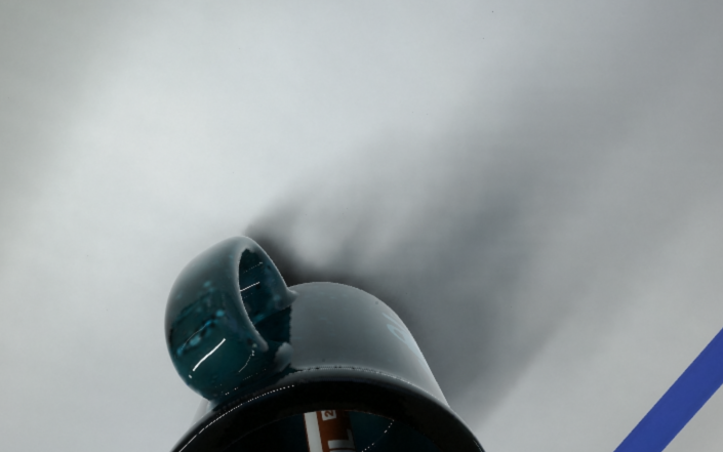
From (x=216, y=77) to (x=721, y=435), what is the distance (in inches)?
12.60

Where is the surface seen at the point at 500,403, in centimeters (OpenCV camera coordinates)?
(7.1, 9.1, 23.2)

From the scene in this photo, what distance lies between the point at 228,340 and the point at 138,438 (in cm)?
13.7

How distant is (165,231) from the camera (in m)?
0.195

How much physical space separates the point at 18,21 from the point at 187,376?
157 mm

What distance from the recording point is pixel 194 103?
7.30 inches

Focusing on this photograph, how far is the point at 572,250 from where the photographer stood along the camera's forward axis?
0.719 ft

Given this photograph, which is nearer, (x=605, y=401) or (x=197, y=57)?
(x=197, y=57)

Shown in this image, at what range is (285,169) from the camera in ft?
0.641

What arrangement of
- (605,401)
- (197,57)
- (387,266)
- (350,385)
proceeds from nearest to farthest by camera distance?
1. (350,385)
2. (197,57)
3. (387,266)
4. (605,401)

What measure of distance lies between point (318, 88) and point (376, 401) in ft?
0.423

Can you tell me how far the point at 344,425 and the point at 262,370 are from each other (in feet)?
0.164

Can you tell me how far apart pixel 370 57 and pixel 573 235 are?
12.6cm

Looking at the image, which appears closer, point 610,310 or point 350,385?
point 350,385

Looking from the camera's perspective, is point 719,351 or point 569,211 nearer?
point 569,211

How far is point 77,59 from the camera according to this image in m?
0.177

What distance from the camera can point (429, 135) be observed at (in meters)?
0.200

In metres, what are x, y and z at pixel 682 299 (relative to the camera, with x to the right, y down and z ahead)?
(0.162, 0.037, 0.232)

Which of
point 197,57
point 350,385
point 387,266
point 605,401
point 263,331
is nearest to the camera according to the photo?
point 350,385

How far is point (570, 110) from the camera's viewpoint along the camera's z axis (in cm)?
20.5

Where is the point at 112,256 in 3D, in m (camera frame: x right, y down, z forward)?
(-0.110, 0.014, 0.194)

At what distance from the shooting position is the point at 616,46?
0.201m

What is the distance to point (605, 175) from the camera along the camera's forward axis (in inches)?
8.39
